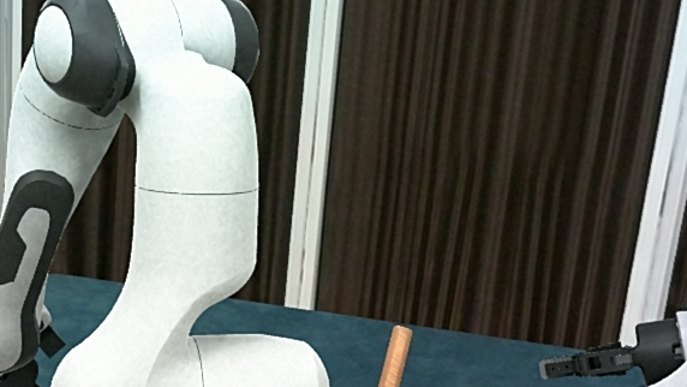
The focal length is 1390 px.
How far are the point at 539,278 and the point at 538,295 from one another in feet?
0.108

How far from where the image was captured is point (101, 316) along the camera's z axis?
2.192 meters

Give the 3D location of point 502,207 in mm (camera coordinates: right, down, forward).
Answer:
(284, 25, 2504)

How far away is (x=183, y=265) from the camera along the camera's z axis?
1.198m

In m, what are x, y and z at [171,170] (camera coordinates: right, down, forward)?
(-0.148, -0.020, 1.191)

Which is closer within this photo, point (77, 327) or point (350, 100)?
point (77, 327)

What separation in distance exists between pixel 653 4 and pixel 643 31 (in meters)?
0.049

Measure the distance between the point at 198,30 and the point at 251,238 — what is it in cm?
19.6

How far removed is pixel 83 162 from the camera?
138.5 cm

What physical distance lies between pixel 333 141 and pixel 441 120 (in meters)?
0.197

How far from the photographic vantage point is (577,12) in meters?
2.379

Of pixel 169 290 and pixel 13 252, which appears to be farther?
pixel 13 252

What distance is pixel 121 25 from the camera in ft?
3.978

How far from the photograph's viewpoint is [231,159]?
1.199 meters

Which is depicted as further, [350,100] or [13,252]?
[350,100]

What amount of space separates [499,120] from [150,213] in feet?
4.374

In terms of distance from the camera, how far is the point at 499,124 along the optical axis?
2458mm

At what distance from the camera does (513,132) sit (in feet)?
8.062

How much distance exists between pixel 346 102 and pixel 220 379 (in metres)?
1.298

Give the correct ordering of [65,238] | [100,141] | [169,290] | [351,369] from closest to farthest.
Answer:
[169,290], [100,141], [351,369], [65,238]

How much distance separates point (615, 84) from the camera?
241.0 centimetres

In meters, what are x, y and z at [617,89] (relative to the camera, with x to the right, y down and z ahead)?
(0.469, -0.178, 2.413)

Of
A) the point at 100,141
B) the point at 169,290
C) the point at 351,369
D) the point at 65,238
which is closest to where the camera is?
the point at 169,290
